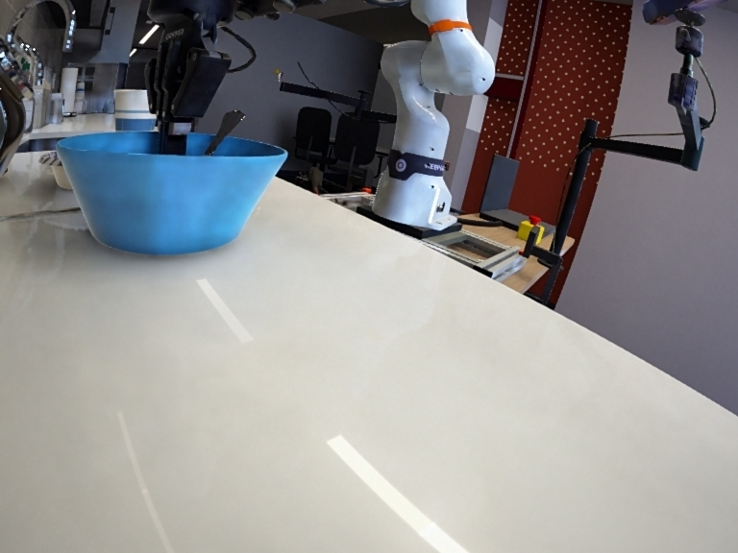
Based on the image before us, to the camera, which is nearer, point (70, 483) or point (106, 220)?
point (70, 483)

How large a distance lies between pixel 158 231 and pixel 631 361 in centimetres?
31.1

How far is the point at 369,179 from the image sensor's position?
109.4 centimetres

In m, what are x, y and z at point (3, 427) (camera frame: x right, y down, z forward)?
(-0.116, 0.048, 0.072)

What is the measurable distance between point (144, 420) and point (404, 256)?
9.30 inches

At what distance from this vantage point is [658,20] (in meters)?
0.27

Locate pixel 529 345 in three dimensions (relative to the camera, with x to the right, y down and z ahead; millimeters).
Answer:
(93, 40, 203)

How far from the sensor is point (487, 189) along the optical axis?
128.9cm

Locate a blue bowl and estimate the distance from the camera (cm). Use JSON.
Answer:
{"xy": [124, 203], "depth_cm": 17.8}

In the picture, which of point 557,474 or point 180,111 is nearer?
point 557,474

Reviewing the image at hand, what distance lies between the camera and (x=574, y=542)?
0.08m

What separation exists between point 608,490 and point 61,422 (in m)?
0.19

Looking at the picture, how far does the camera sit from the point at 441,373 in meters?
0.16

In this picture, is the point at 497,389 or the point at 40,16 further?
the point at 40,16

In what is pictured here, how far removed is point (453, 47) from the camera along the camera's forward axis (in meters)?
0.60

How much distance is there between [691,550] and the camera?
0.239 ft

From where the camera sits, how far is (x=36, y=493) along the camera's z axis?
0.06 meters

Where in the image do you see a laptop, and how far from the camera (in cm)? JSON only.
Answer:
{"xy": [494, 195], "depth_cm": 137.2}

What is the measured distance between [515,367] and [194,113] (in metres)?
0.28

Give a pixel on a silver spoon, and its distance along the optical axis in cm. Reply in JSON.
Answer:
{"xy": [235, 115], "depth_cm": 35.1}
